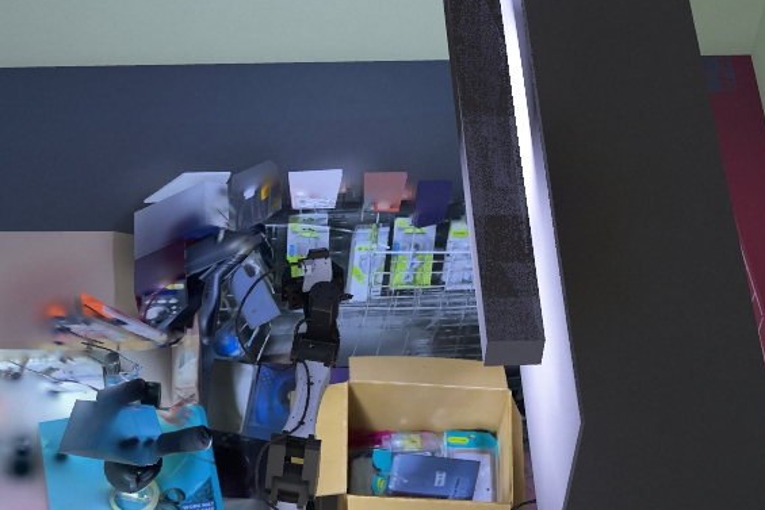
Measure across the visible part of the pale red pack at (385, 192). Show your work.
Actual size: about 7.2 cm
Edge pixels: (364, 192), (403, 192)
Apparent size = 403 - 364 = 39 px
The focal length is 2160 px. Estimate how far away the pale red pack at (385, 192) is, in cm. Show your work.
Distance = focal length * actual size / apparent size = 2160 * 7.2 / 39 = 398.8 cm
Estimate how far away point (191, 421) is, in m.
4.176
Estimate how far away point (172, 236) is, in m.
3.910
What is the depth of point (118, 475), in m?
3.931
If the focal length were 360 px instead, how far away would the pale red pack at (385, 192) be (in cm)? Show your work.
Distance = focal length * actual size / apparent size = 360 * 7.2 / 39 = 66.5 cm
